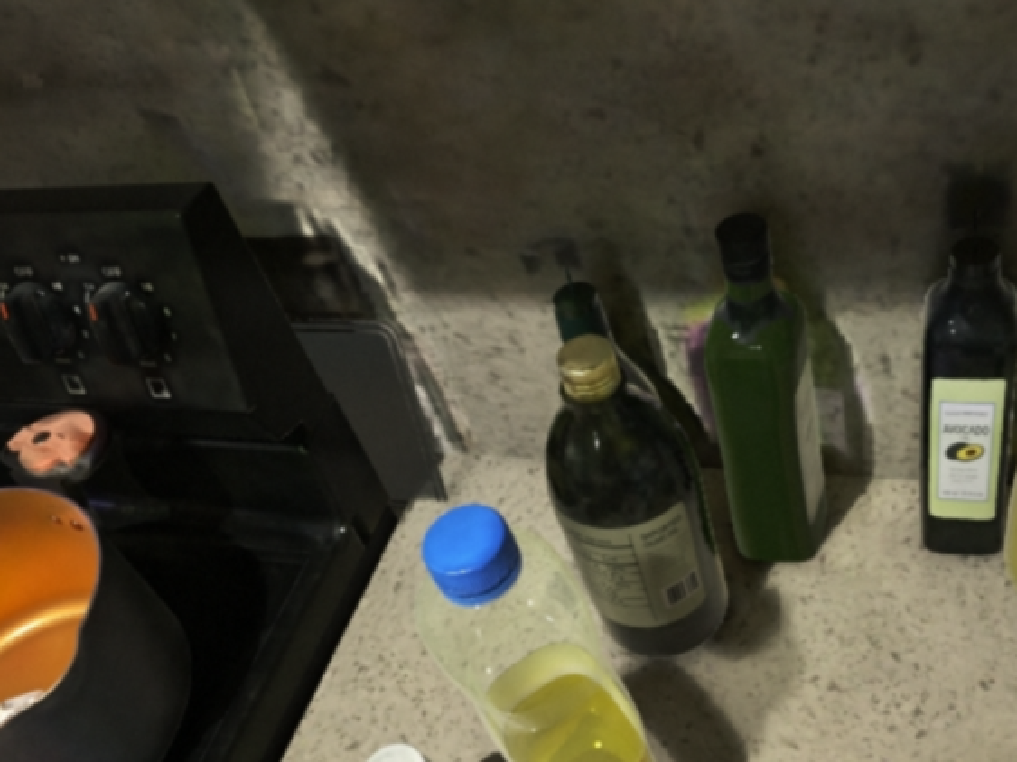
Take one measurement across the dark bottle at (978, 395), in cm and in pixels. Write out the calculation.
Actual size ≈ 5.4 cm
Edge pixels: (919, 394), (1014, 397)
Apparent size = sqrt((1014 - 919)^2 + (397 - 394)^2) = 95 px
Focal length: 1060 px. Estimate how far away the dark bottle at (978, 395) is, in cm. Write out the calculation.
Distance = focal length * actual size / apparent size = 1060 * 5.4 / 95 = 60.3 cm
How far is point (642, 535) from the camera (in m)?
0.629
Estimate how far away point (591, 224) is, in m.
0.698
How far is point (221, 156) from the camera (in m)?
0.741
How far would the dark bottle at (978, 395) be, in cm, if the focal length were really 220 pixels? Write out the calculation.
Distance = focal length * actual size / apparent size = 220 * 5.4 / 95 = 12.5 cm
